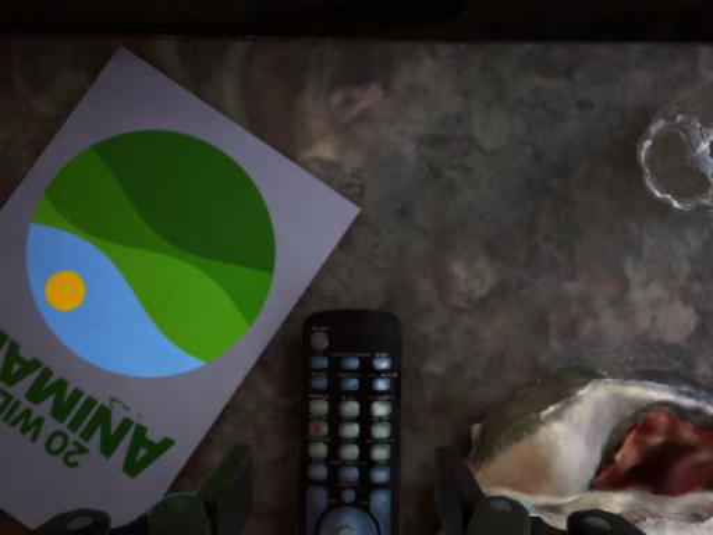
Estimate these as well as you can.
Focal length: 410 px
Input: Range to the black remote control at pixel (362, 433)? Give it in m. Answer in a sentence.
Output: The black remote control at pixel (362, 433) appears at a camera distance of 0.181 meters.
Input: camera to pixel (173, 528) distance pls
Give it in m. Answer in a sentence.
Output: Pixel (173, 528) appears at a camera distance of 0.086 meters.
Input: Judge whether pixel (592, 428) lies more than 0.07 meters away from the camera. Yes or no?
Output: yes
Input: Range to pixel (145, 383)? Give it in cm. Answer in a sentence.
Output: The distance between the lens and pixel (145, 383) is 20.6 centimeters.
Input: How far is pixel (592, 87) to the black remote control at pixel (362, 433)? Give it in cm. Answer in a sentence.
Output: The Euclidean distance from pixel (592, 87) to the black remote control at pixel (362, 433) measures 21.5 centimeters.
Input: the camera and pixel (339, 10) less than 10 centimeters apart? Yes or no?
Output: no
